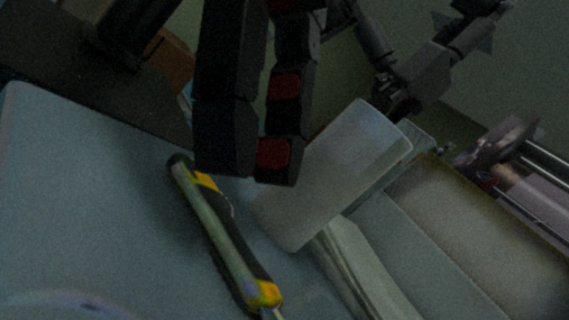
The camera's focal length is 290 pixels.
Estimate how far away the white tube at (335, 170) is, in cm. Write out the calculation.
True size ≈ 18.0 cm
Edge pixels: (268, 236), (388, 119)
Size in the image = √((388 - 268)² + (236 - 119)²) = 168 px
Depth = focal length × true size / size in the image = 290 × 18.0 / 168 = 31.1 cm
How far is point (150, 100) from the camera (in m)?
0.850
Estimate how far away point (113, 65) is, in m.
0.845
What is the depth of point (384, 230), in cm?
51.8
